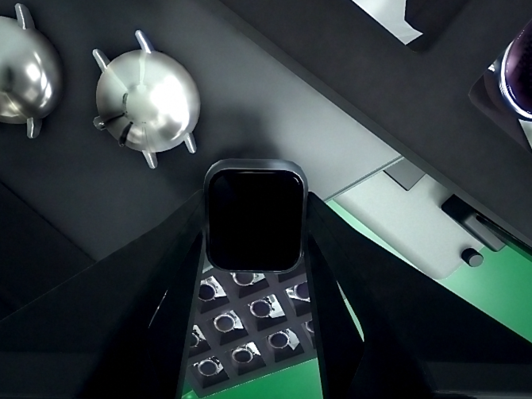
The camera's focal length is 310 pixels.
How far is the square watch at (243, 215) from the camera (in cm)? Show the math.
Physical size ≈ 3.6 cm
Edge pixels: (204, 215), (305, 217)
Apparent size = sqrt((305 - 204)^2 + (217 - 215)^2) = 101 px
Depth = focal length * physical size / apparent size = 310 * 3.6 / 101 = 11.0 cm
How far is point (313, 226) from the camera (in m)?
0.097
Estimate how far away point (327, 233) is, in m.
0.081
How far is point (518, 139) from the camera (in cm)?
11.9
